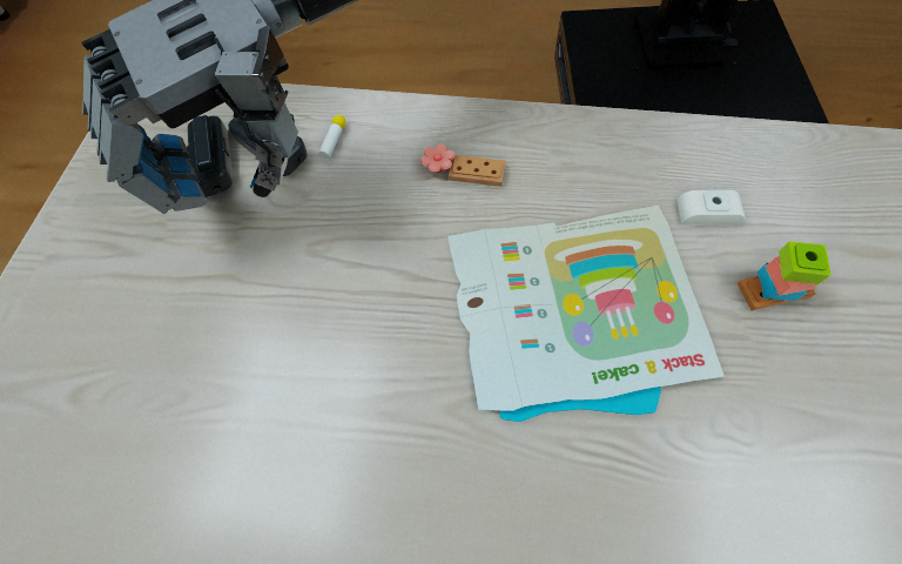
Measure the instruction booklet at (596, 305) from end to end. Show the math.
Physical size ≈ 23.5 cm
Edges: (463, 325), (692, 292)
Apparent size = √((692 - 463)² + (325 - 292)²) = 231 px
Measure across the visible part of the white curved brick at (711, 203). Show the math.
Physical size ≈ 3.7 cm
Edges: (711, 190), (711, 224)
Apparent size = 224 - 190 = 34 px
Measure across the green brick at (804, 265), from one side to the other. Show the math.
Physical size ≈ 3.6 cm
Edges: (802, 282), (807, 243)
Apparent size = √((807 - 802)² + (282 - 243)²) = 39 px
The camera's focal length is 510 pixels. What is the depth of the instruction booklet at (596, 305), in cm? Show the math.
Depth = focal length · physical size / apparent size = 510 · 23.5 / 231 = 51.9 cm
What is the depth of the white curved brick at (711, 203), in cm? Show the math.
Depth = focal length · physical size / apparent size = 510 · 3.7 / 34 = 55.5 cm
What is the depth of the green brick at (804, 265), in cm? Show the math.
Depth = focal length · physical size / apparent size = 510 · 3.6 / 39 = 47.1 cm
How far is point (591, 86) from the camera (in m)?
1.149
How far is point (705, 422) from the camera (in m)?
0.465
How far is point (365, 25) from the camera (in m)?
1.859
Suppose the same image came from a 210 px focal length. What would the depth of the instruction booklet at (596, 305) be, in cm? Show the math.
Depth = focal length · physical size / apparent size = 210 · 23.5 / 231 = 21.4 cm
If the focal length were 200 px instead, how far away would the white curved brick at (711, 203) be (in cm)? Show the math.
Depth = focal length · physical size / apparent size = 200 · 3.7 / 34 = 21.8 cm
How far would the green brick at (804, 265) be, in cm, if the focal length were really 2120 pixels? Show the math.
Depth = focal length · physical size / apparent size = 2120 · 3.6 / 39 = 195.7 cm
